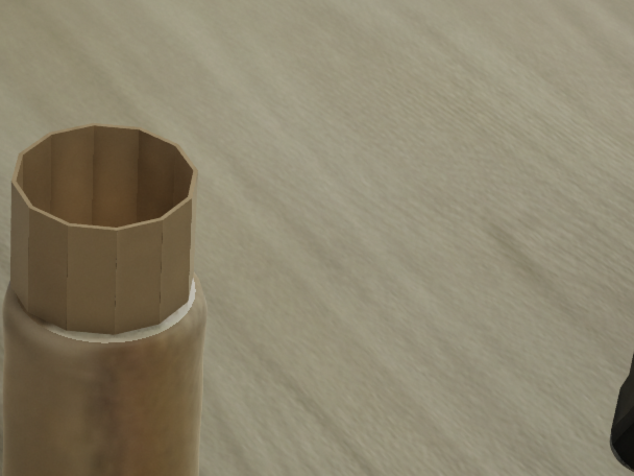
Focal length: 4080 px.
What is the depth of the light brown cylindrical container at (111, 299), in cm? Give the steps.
True size ≈ 6.3 cm
Endpoints: (4, 299), (205, 299)
Size in pixels = 205 - 4 = 201 px
Distance = focal length × true size / size in pixels = 4080 × 6.3 / 201 = 127.9 cm
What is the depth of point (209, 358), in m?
1.536
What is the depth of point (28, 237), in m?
1.255
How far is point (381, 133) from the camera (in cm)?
167.0
